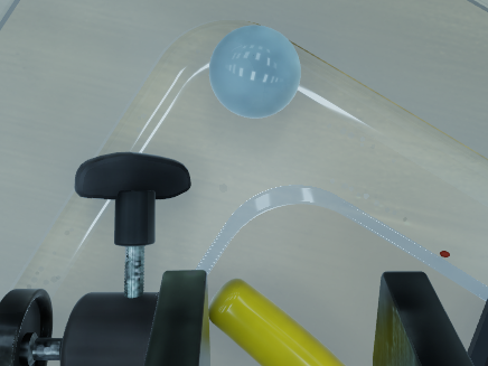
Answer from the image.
[request] What is the projected distance from the fingertips to the yellow hex key at pixel (270, 340) along the approach direction? Answer in millimetres. Return JSON.
[reply] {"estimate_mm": 32}
[request] What is the projected distance from the fingertips to the small pale blue ball at pixel (247, 62) along the approach direction? Answer in millimetres. Return JSON.
[reply] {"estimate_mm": 50}
[request] What is the projected distance from the fingertips to point (144, 202) along the approach direction? Answer in millimetres. Return JSON.
[reply] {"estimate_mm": 47}
[request] What is the projected distance from the fingertips to point (470, 352) along the approach direction? Answer in millimetres. Return JSON.
[reply] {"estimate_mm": 35}
[request] Give me the in-plane correction for aiming the gripper at the small pale blue ball at pixel (247, 62). Answer in millimetres. Return JSON. Count right and up as positive.
[reply] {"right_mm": -8, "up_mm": 33}
[request] how to center the jaws on the yellow hex key at pixel (270, 340)? left or right, up or down, how much
Answer in millimetres. Return JSON. Count right and up as positive.
[reply] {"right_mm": -2, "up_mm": -36}
[request] Tell me if the tool tip is pointed at point (144, 202) with no more than 10 millimetres of miss. Return JSON.
[reply] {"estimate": false}
